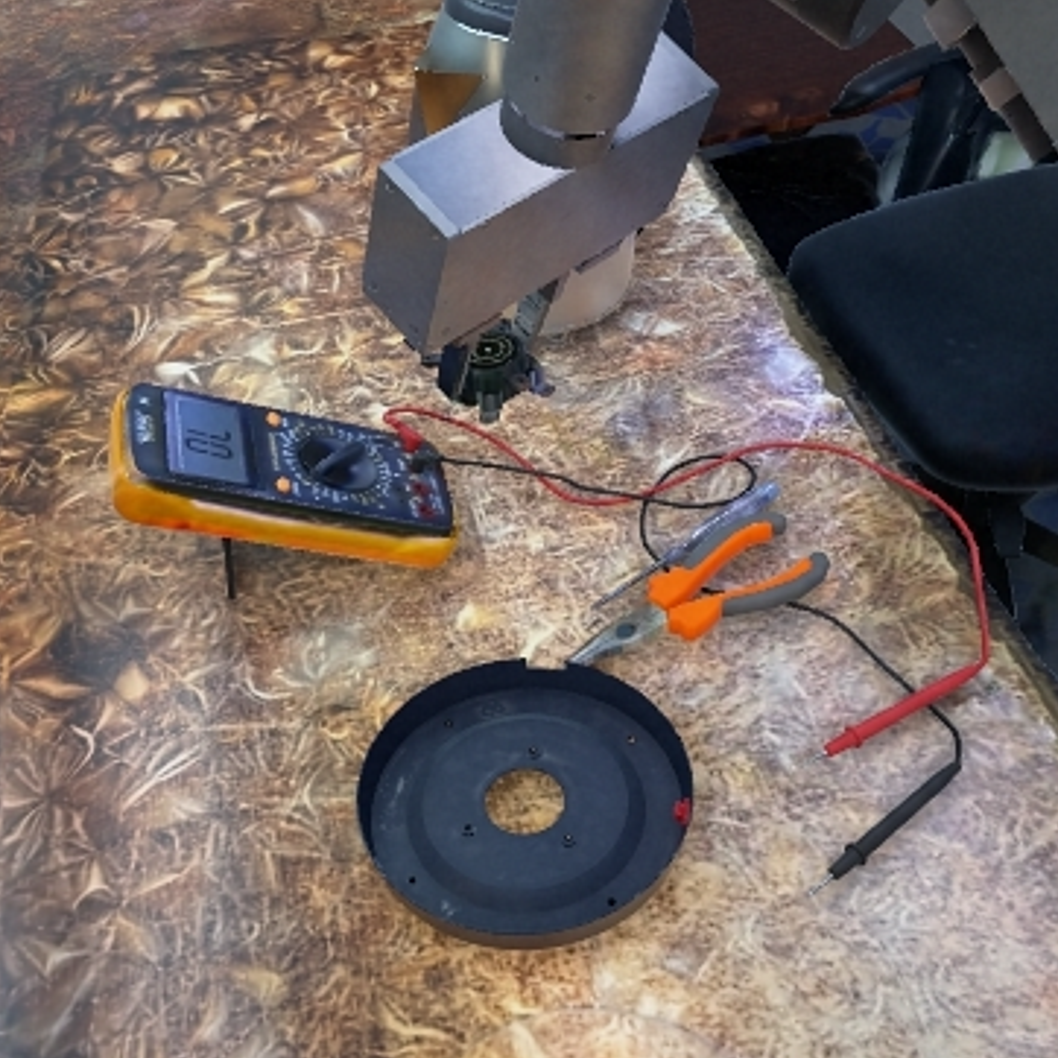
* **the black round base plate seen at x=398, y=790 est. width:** 15.6 centimetres
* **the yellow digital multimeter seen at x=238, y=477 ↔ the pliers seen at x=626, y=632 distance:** 21.3 centimetres
